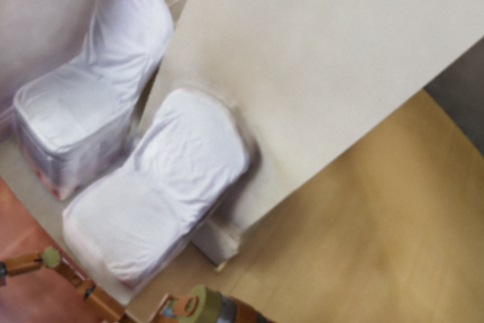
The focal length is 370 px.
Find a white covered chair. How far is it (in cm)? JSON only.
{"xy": [194, 162], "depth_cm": 134.7}
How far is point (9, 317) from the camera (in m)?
0.751
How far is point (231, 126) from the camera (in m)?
1.197
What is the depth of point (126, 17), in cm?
134.5
